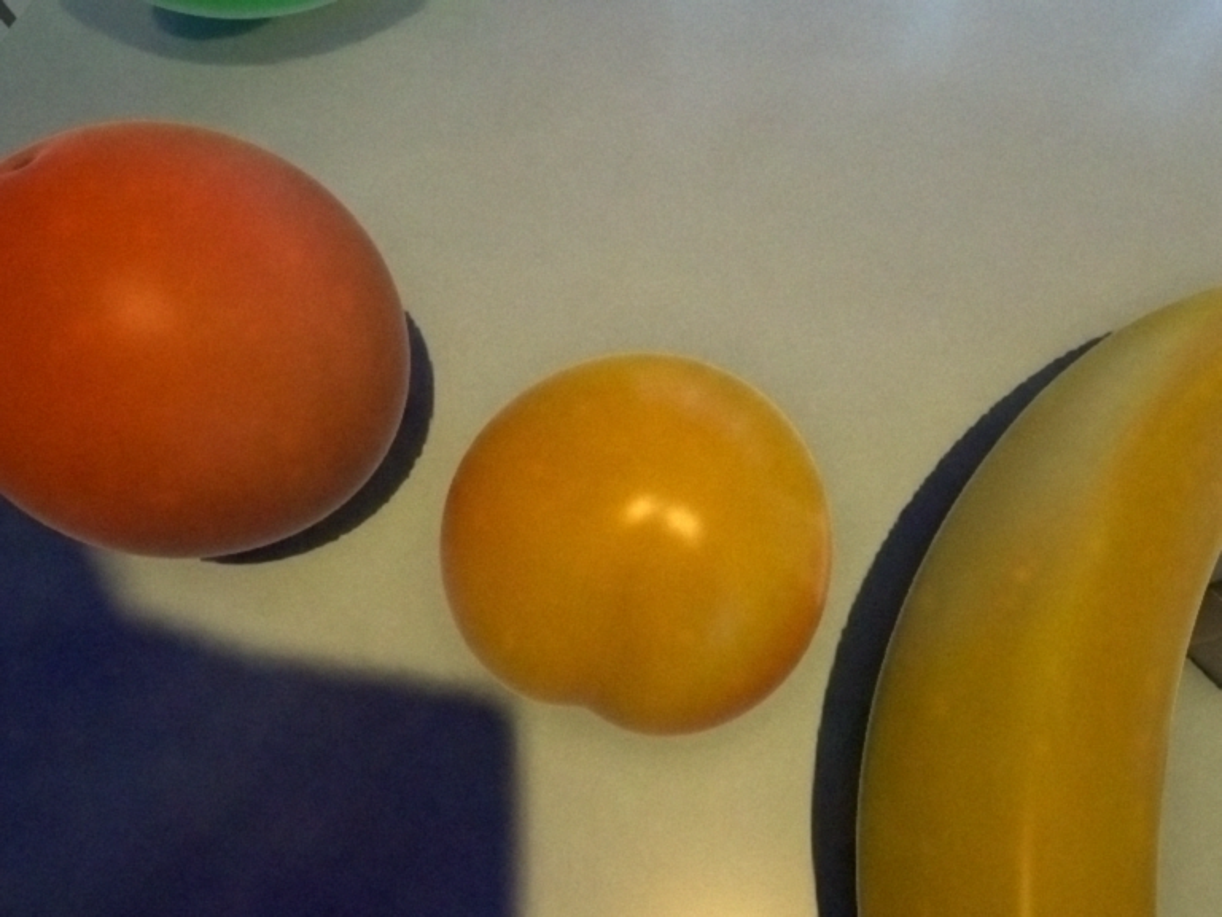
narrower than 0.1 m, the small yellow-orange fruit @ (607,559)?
Yes.
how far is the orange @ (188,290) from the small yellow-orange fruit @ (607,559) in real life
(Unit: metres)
Approximately 0.065 m.
